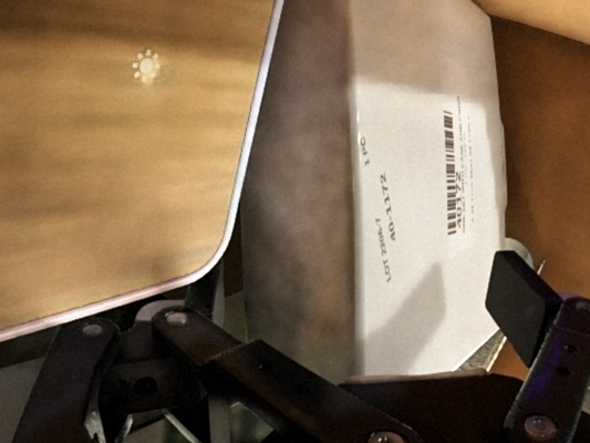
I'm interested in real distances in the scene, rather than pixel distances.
A straight line from pixel (275,156) to pixel (501,164) would be 13.1 centimeters long.
The camera is separated from pixel (134,398) by 10.5 centimeters.
Relative to the camera, pixel (501,164) is deeper than pixel (313,60) by 9.4 centimeters.
